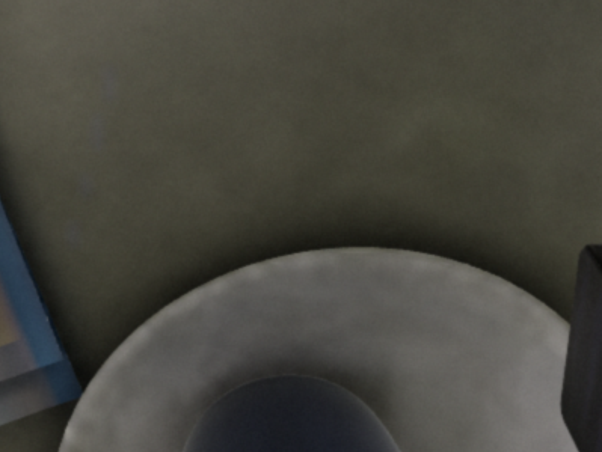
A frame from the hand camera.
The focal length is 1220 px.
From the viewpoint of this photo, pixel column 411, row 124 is 277 mm away.
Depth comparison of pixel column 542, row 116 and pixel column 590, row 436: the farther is pixel column 542, row 116.
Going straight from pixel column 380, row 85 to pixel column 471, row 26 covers 23 mm.
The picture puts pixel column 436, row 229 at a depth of 288 mm.
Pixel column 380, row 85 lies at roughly 273 mm from the camera.
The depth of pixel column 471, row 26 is 270 mm.
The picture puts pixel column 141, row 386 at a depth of 284 mm.
